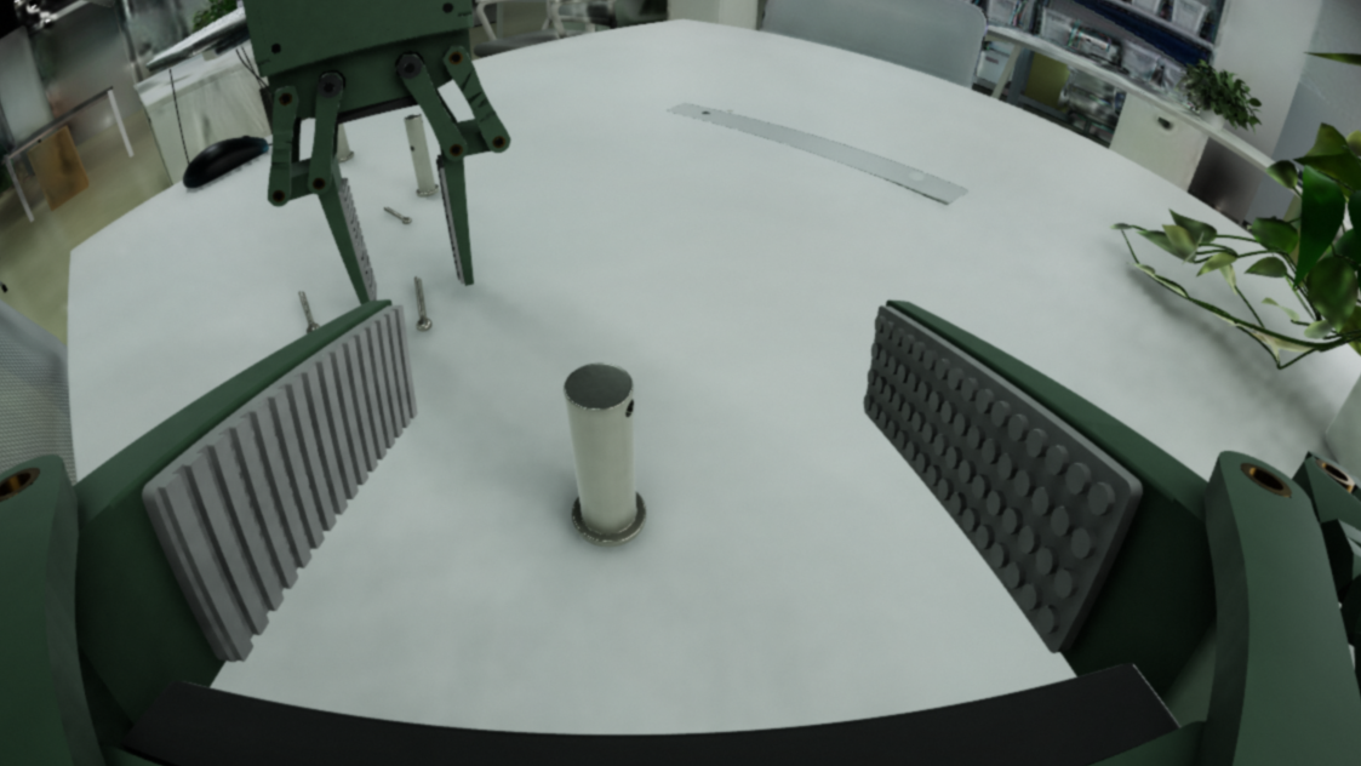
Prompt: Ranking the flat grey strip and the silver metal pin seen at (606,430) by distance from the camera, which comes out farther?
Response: The flat grey strip.

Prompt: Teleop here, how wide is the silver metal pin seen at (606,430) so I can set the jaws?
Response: Approximately 19 mm.

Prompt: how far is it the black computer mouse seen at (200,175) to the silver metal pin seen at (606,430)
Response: Approximately 652 mm.

